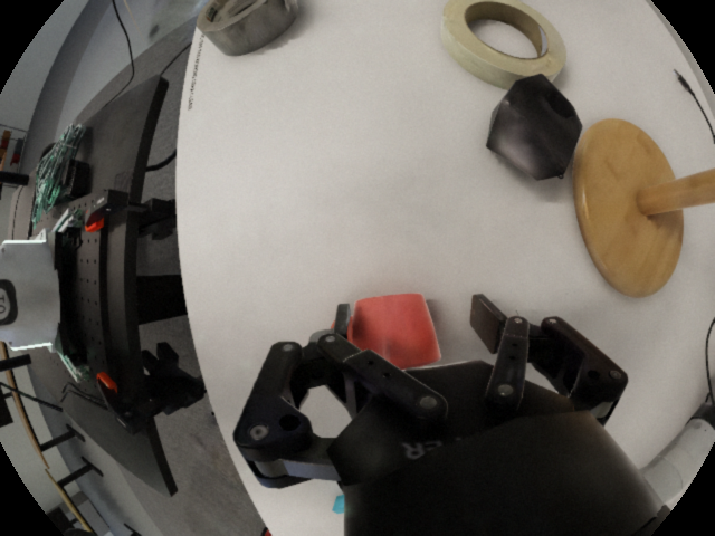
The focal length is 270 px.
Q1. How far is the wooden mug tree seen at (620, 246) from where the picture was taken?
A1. Approximately 5.8 inches.

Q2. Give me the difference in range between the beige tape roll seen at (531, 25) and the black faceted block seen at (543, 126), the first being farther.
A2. Approximately 0.9 inches.

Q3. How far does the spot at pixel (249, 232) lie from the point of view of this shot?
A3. Approximately 8.3 inches.

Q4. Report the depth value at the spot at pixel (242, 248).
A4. Approximately 8.4 inches.

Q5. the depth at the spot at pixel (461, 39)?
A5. Approximately 6.0 inches.

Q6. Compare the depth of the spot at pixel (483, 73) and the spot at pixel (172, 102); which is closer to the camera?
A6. The spot at pixel (483, 73).

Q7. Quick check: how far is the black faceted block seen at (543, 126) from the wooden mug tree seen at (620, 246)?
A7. Approximately 4.8 inches.

